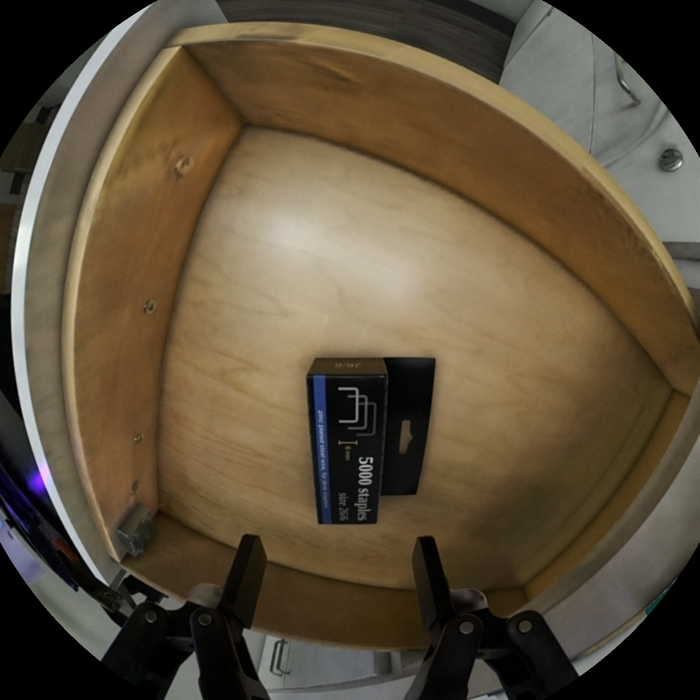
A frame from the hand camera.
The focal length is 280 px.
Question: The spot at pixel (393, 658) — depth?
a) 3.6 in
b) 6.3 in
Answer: b

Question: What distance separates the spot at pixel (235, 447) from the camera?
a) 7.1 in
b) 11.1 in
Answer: a

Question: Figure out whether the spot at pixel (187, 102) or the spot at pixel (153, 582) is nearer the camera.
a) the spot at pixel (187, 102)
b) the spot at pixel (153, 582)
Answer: a

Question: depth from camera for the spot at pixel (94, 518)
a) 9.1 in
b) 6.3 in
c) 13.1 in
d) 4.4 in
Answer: d

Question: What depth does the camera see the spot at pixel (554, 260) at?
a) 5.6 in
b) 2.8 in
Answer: a

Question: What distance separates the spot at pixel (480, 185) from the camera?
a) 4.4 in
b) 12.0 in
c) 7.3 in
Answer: a

